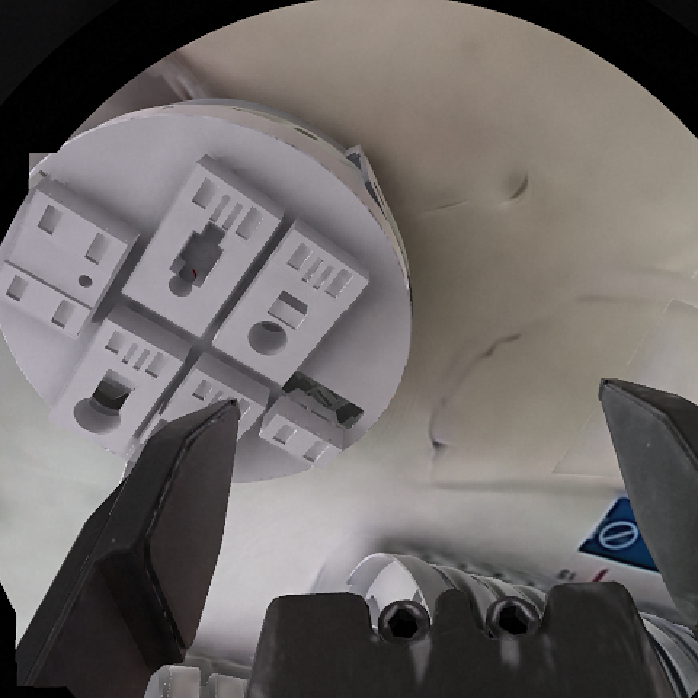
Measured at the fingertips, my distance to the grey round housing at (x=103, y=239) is 7.9 cm.
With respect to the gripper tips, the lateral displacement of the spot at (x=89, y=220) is 7.2 cm left.
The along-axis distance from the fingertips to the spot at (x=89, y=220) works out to 1.2 cm.
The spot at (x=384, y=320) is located 2.4 cm from the end effector's fingertips.
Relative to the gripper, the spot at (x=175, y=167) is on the left.
